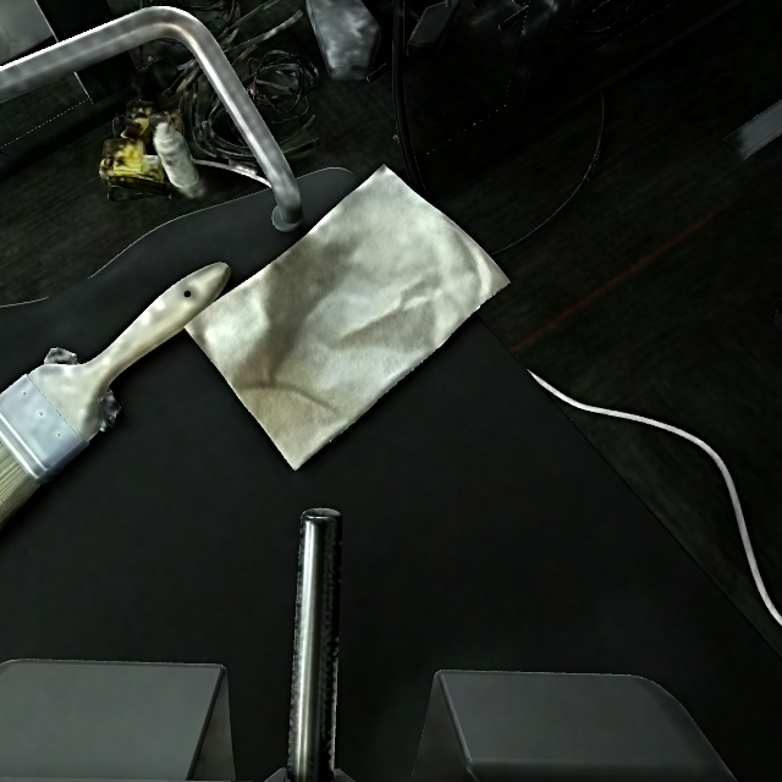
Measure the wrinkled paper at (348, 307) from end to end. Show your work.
Real size ≈ 15.7 cm
Opposite edges: (239, 398), (453, 222)
Size in the image = √((453 − 239)² + (398 − 222)²) = 277 px
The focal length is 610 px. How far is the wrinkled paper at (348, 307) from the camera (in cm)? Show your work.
Depth = focal length × real size ÷ size in the image = 610 × 15.7 ÷ 277 = 34.6 cm
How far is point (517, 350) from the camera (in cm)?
108.3
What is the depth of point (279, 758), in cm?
28.3
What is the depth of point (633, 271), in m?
1.12
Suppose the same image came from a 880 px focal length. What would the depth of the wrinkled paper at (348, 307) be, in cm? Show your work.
Depth = focal length × real size ÷ size in the image = 880 × 15.7 ÷ 277 = 49.9 cm
